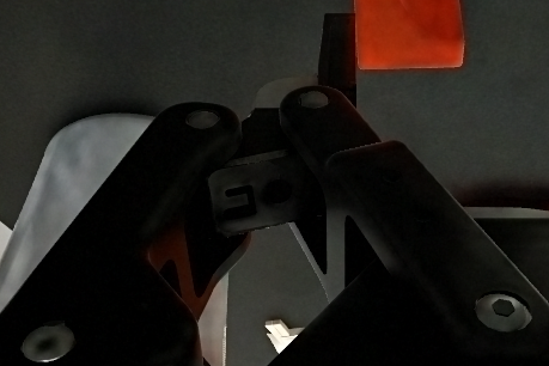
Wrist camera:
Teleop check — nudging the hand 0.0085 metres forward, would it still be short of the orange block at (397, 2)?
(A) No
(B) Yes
(B) Yes

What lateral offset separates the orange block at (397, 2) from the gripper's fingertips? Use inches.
0.7 inches to the left.

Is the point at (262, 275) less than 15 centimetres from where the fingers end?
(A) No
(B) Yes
(A) No

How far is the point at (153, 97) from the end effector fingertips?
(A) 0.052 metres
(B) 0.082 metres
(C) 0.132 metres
(C) 0.132 metres

